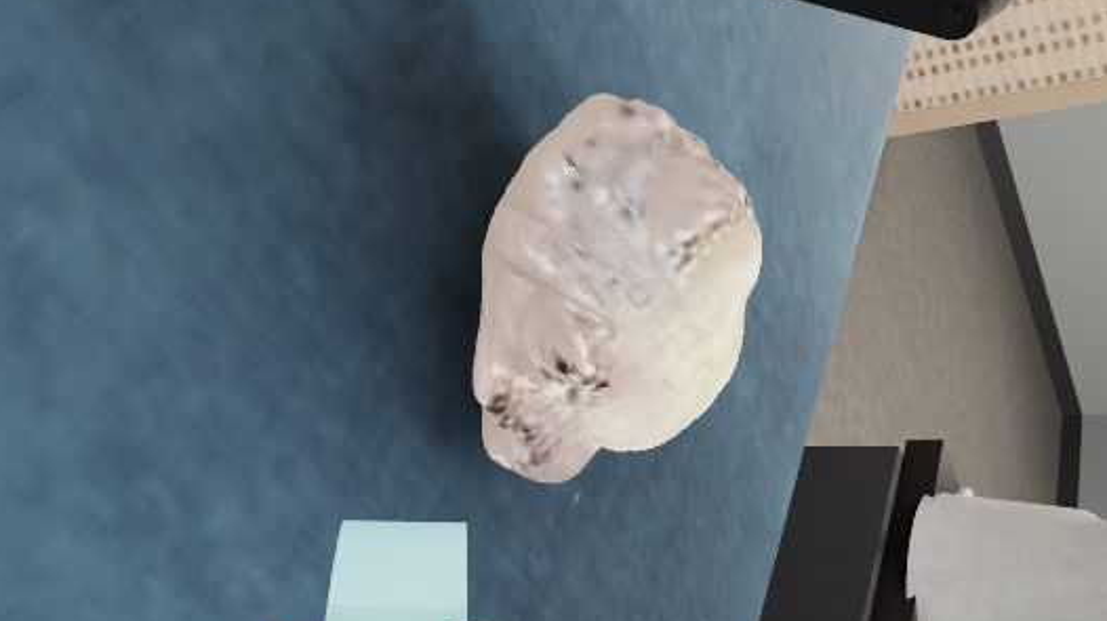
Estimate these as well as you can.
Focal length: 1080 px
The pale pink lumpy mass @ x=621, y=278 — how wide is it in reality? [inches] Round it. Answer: 3in
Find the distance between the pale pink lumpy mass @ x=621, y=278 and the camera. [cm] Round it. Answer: 30cm
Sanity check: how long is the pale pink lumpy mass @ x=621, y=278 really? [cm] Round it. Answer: 12cm
